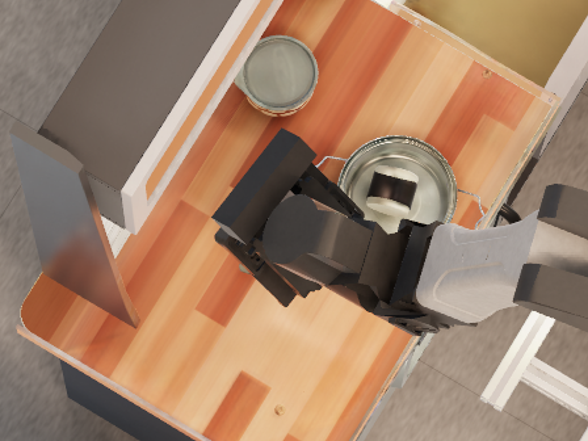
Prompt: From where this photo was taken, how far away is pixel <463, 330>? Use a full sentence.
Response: From where the picture was taken, pixel <463, 330> is about 3.95 m away.

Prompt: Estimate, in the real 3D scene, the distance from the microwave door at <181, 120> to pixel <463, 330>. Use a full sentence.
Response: The straight-line distance between the microwave door at <181, 120> and pixel <463, 330> is 1.04 m.

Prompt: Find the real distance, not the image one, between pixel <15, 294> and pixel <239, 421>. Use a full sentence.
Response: Going straight from pixel <15, 294> to pixel <239, 421> covers 0.60 m.

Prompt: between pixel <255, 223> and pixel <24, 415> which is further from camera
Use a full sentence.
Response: Seen from the camera, of pixel <255, 223> and pixel <24, 415> the further one is pixel <24, 415>.

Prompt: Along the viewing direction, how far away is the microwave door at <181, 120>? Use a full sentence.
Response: Along the camera's viewing axis, the microwave door at <181, 120> is 2.96 m out.

